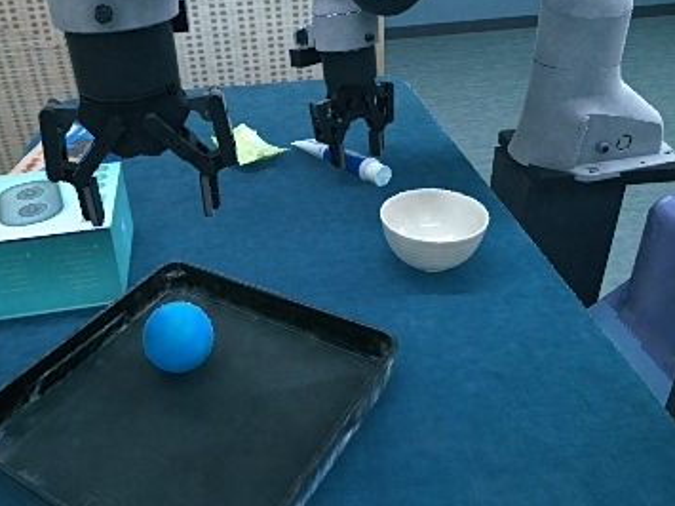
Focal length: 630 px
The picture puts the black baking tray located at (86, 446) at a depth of 519 millimeters.
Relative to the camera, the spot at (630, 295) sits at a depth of 886 millimeters.
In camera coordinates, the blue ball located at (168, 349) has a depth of 555 millimeters.
